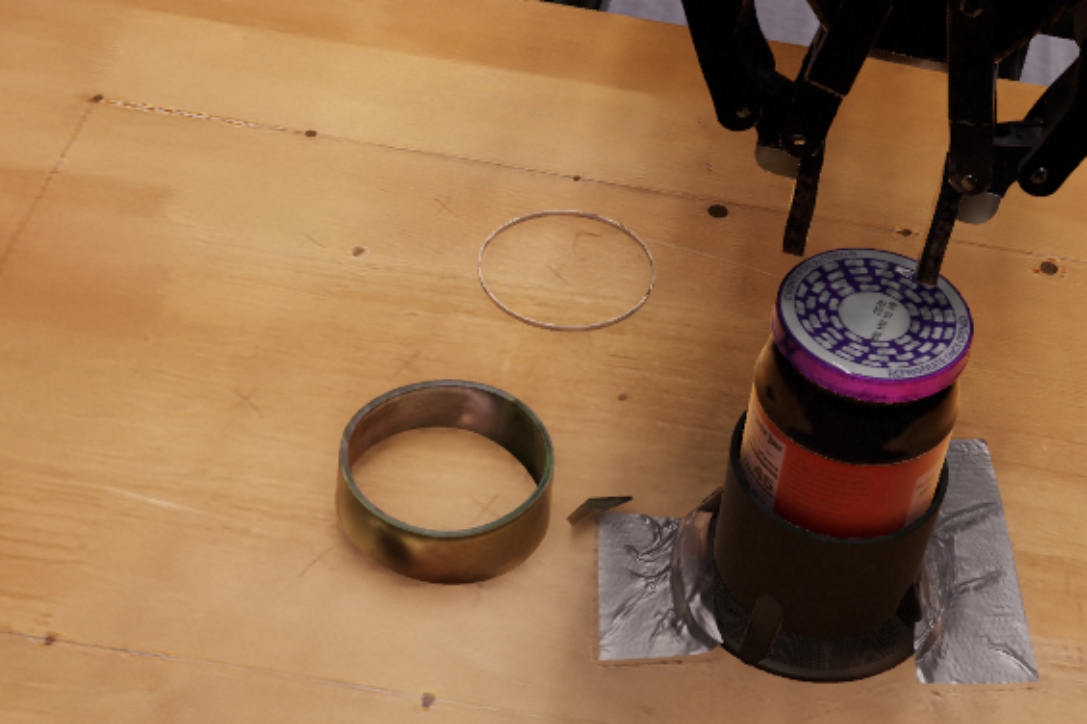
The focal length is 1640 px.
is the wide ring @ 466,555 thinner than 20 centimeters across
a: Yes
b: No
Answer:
a: Yes
